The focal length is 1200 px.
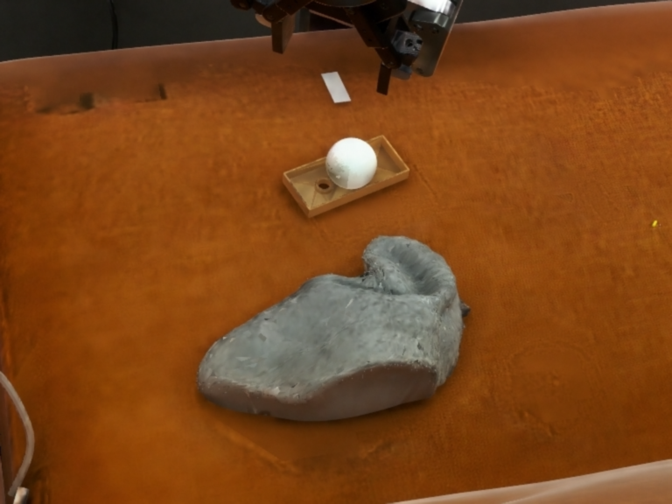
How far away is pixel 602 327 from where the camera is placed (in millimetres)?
835

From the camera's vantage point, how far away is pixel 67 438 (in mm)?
758

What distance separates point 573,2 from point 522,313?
103.9cm

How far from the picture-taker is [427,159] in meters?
0.917

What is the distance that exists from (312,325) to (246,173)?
18.8 cm

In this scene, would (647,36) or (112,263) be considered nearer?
(112,263)

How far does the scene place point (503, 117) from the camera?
3.116 feet

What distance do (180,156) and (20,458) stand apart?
0.257 meters

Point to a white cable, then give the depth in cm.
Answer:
[25, 464], 74.3 cm

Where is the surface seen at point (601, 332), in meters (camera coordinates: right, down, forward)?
(0.185, 0.056, 0.832)

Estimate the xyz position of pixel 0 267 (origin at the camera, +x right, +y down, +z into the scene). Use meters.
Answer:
(-0.236, 0.011, 0.843)

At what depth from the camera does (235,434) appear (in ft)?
2.503

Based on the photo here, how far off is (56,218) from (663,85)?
0.500 metres

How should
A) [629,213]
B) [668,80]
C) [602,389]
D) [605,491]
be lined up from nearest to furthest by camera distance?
[605,491] < [602,389] < [629,213] < [668,80]

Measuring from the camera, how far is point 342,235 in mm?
866

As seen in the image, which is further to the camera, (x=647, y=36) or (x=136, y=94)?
(x=647, y=36)

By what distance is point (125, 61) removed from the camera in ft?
3.257

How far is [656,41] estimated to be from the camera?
102.5 cm
